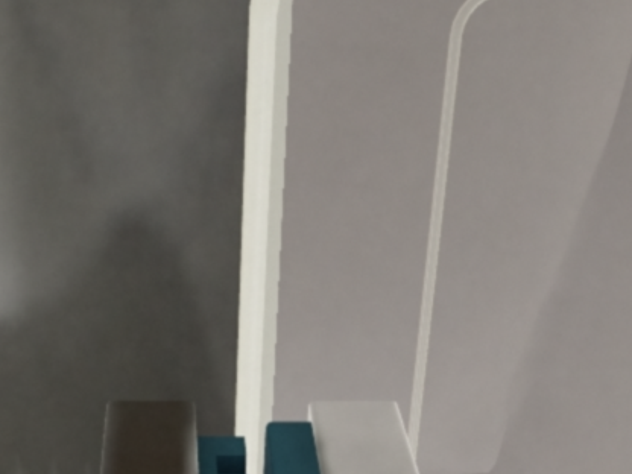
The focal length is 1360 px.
Q: Give me the range from the camera to the spot at pixel (50, 110).
[A] 4.2 inches
[B] 2.1 inches
[C] 5.9 inches
[D] 3.0 inches
A: C
Q: So how far is the spot at pixel (105, 236) from the spot at pixel (50, 110)?
[A] 0.1 inches
[B] 0.4 inches
[C] 0.2 inches
[D] 0.8 inches
A: D
Q: Tell me if the spot at pixel (178, 23) is nearer to the camera than 8.2 inches.
[A] No
[B] Yes
A: B
Q: Distance of the spot at pixel (91, 423) relative to the spot at pixel (164, 388)?
A: 0.4 inches
Q: What distance separates the spot at pixel (29, 459) from the camera?
[A] 6.1 inches
[B] 3.8 inches
[C] 2.4 inches
A: A
